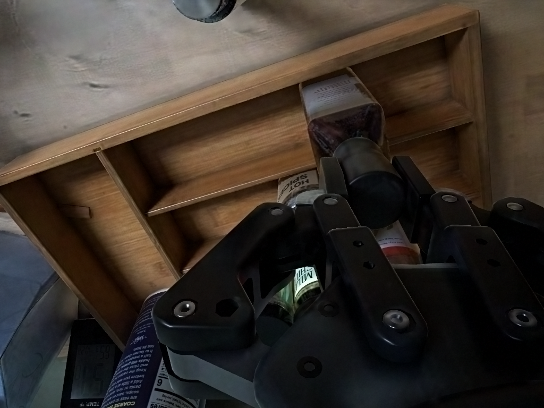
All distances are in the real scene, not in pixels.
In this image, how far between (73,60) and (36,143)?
8.4 cm

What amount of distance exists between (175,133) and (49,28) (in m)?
0.12

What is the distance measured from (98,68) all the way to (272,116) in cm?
13.9

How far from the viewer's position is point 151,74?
11.83 inches

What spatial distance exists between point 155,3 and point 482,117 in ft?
0.79

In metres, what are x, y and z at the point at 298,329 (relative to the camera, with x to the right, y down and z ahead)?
(0.006, 0.028, 0.087)

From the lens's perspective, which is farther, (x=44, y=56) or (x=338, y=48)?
(x=44, y=56)

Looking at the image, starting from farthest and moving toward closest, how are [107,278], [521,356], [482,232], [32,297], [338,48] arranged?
[107,278] → [32,297] → [338,48] → [482,232] → [521,356]

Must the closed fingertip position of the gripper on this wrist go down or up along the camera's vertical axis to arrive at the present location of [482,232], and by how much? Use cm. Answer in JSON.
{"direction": "down", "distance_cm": 2.0}

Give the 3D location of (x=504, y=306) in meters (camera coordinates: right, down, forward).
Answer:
(0.049, 0.022, 0.081)

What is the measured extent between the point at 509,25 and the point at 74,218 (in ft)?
1.28

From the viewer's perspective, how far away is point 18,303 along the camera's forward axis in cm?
31.7

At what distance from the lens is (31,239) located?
1.045 ft

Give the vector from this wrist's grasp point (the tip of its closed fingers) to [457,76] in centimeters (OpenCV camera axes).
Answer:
(9.0, -7.7, 9.8)

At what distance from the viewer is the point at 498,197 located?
35.3cm

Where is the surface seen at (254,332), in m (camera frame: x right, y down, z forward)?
(-0.004, 0.030, 0.091)

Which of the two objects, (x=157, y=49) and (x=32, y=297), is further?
(x=32, y=297)

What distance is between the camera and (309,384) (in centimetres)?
7.5

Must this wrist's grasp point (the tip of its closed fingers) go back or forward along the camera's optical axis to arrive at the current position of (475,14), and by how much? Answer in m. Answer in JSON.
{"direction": "forward", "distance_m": 0.054}

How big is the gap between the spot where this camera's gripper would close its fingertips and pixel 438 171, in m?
0.19

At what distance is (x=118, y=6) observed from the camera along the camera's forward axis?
0.907 feet

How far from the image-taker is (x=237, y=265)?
103 mm

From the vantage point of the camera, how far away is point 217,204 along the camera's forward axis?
1.147 feet

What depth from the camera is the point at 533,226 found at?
0.12 meters

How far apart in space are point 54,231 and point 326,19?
285mm

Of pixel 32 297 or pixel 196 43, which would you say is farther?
pixel 32 297

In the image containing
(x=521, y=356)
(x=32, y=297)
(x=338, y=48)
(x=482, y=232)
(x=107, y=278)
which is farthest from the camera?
(x=107, y=278)
